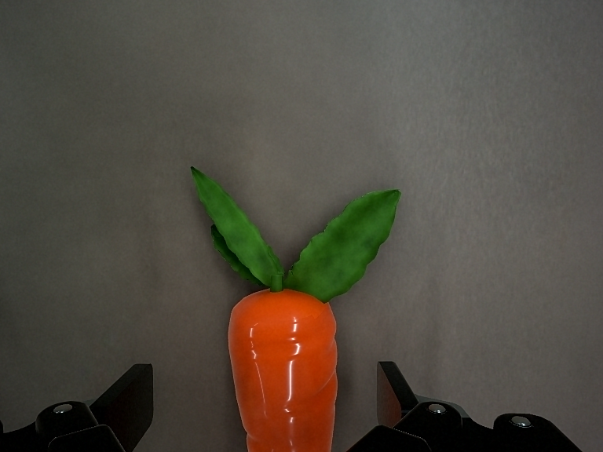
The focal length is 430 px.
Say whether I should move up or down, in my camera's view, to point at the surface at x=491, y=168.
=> Up from the camera's view.
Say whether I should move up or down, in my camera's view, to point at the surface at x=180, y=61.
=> Up from the camera's view.
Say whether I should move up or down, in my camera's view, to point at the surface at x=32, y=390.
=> Down from the camera's view.
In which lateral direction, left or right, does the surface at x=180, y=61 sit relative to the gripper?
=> Hmm, left.
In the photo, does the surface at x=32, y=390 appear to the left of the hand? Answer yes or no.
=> yes
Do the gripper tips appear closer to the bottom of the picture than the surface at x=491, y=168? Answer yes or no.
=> Yes.
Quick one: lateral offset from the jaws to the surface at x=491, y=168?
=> That's 9.6cm right.
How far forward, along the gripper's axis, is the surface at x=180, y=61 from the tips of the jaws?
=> That'd be 3.1cm.
